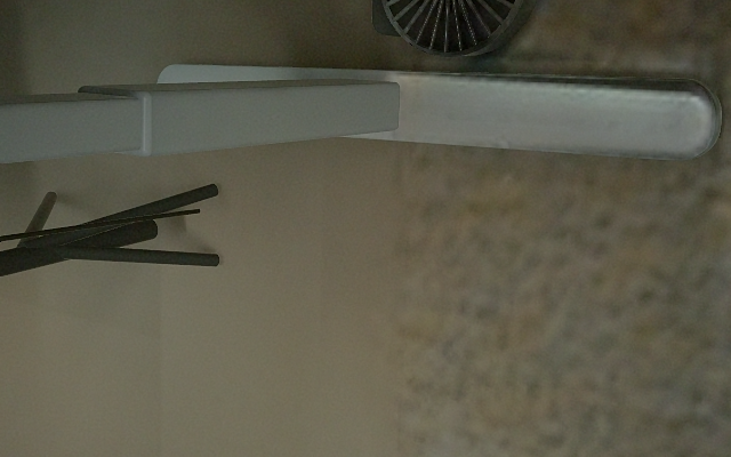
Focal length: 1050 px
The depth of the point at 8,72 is 4.8 feet.
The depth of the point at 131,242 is 4.0 feet.
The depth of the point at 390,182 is 3.7 feet.
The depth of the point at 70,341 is 4.8 feet.
